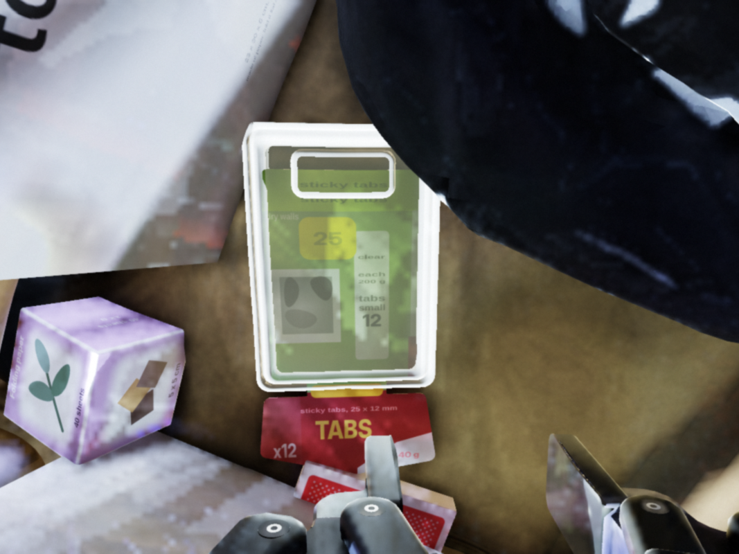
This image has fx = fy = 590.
(1) Out of the green blister pack seen at 330,251 and the point at 638,291, which one is the farther away?
Solution: green blister pack seen at 330,251
(2) From the camera's point of view, is the point at 82,329 more than 12cm away? Return a boolean.
Solution: True
(3) Judge whether the small lilac box seen at 113,377 lies more than 10cm away from the camera. Return a boolean.
Solution: True
(4) I want the one farther from the camera, the point at 75,477 or the point at 689,37.
Solution: point at 75,477
